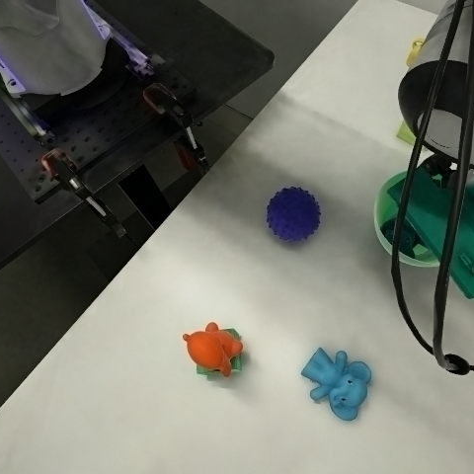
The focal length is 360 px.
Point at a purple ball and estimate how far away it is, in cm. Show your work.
Position in the image: (298, 206)
Endpoints: (267, 214), (320, 214)
Size in the image = 320 − 267 = 53 px
True size ≈ 8.0 cm
Distance = focal length × true size ÷ size in the image = 360 × 8.0 ÷ 53 = 54.3 cm
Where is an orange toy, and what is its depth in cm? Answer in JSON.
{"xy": [213, 351], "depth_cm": 41.1}
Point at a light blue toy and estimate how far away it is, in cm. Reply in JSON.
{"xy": [332, 375], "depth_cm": 48.3}
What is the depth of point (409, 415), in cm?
48.3
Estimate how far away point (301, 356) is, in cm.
52.3
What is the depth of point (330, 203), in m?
0.617
